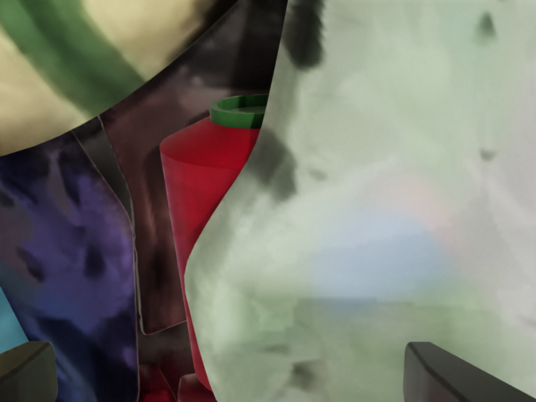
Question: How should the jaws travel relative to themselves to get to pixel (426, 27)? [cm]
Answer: Should be 4.8 cm right, 5.9 cm up and 7.0 cm forward.

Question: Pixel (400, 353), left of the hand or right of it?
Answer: Right, that's it.

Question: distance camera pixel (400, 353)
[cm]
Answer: Depth: 17.5 cm.

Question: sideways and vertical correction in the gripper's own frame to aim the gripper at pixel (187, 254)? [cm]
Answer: Aligning the claw with pixel (187, 254) in the end effector's frame takes 2.2 cm left and 1.8 cm down.

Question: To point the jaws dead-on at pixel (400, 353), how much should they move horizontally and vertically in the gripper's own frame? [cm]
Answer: To center pixel (400, 353) on the tool axis, the gripper moves 4.3 cm right and 2.7 cm down.

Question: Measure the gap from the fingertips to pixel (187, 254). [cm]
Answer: Roughly 11.5 cm.

